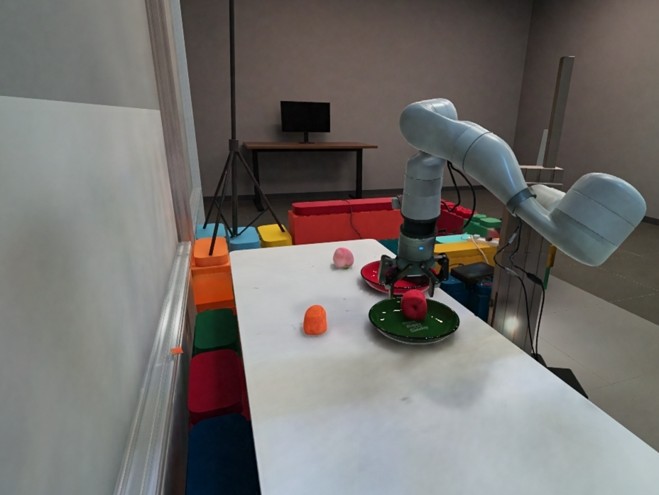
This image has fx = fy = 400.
The green plate seen at (422, 331) is how far from the camera? Give it in metres. 0.937 m.
The spot at (220, 346) closer than the spot at (623, 218)? True or false? False.
What distance is there between the spot at (220, 346) and the green plate seen at (422, 331)? Give it in metres. 0.683 m.
The spot at (217, 265) is how far from the camera? Give it in metres. 1.688 m.
I'd like the distance from the camera to the spot at (300, 243). Give it in metres. 1.908 m.
